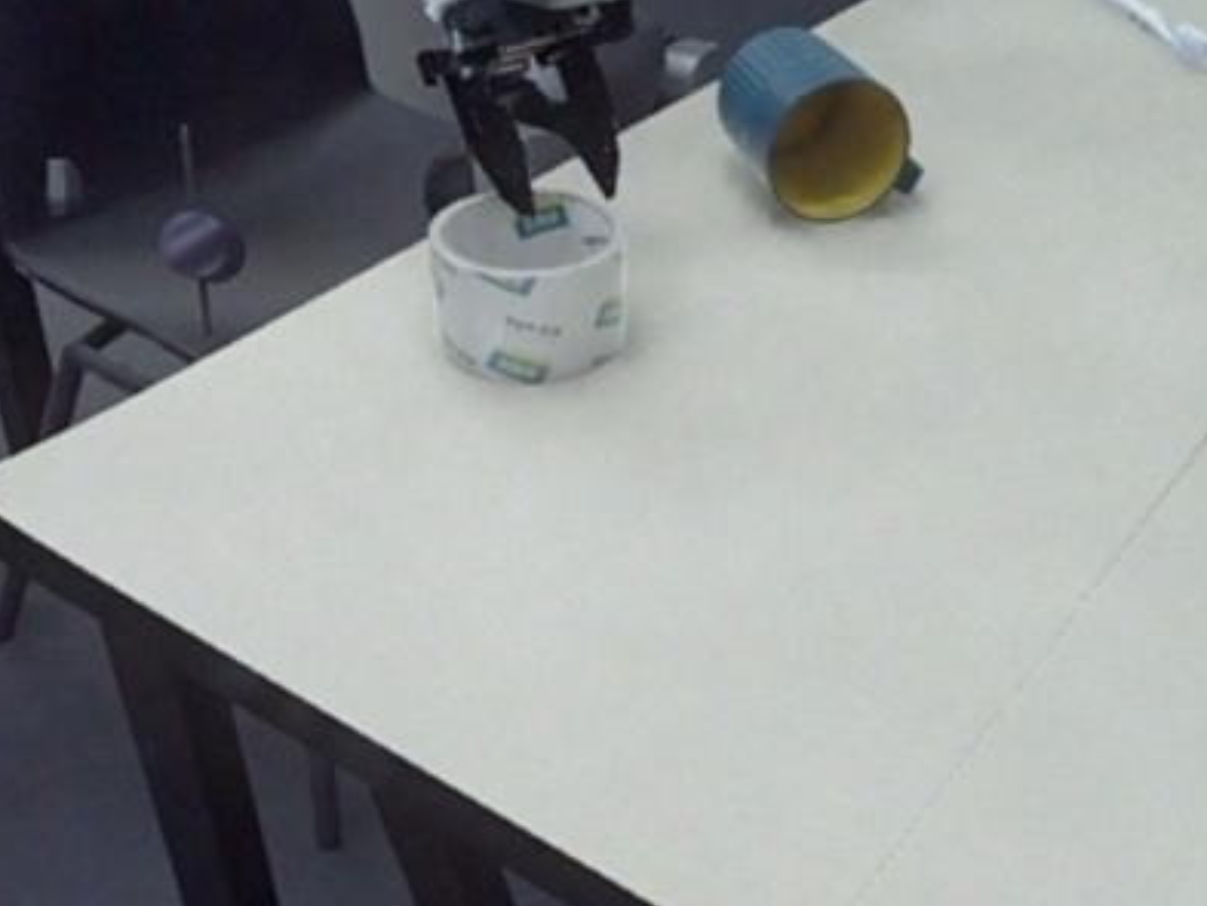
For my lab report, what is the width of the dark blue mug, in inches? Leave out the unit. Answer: 3.1
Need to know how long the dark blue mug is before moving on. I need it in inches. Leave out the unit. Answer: 4.6
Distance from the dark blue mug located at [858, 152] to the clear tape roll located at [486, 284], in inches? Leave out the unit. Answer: 11.3
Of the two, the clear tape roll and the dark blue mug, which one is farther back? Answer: dark blue mug
